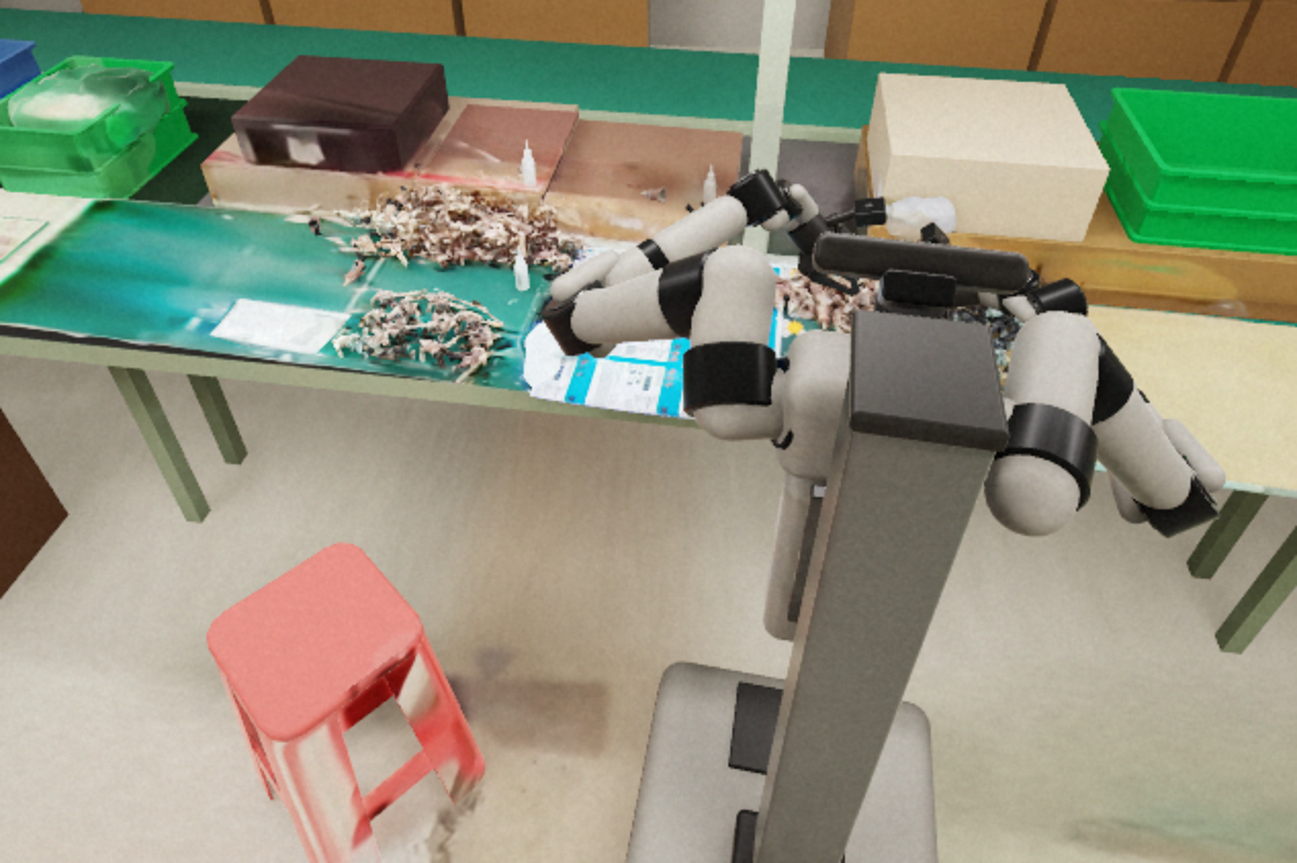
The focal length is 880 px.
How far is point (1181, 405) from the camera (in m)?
1.327
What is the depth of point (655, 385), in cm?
135.5
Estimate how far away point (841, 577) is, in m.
0.752
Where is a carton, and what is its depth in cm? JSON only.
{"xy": [958, 148], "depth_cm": 146.8}
